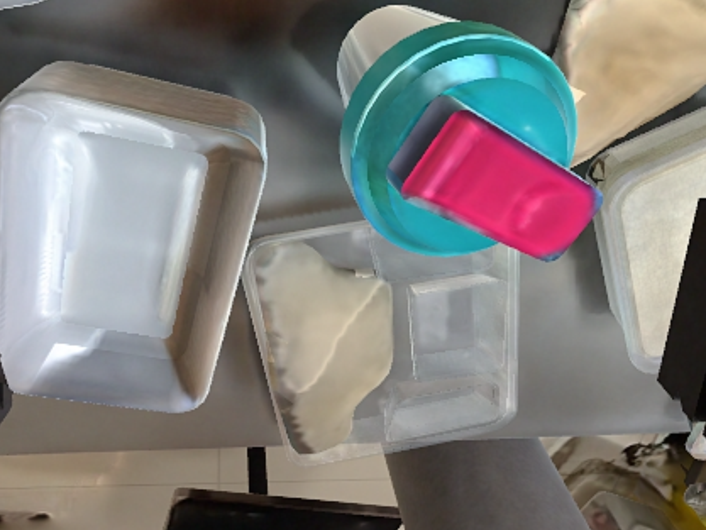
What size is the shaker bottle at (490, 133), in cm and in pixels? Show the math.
True size ≈ 9.3 cm
Endpoints: (342, 127), (577, 138)
Apparent size = √((577 − 342)² + (138 − 127)²) = 235 px
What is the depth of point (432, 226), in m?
0.243
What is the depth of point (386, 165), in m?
0.228
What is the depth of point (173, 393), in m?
0.349
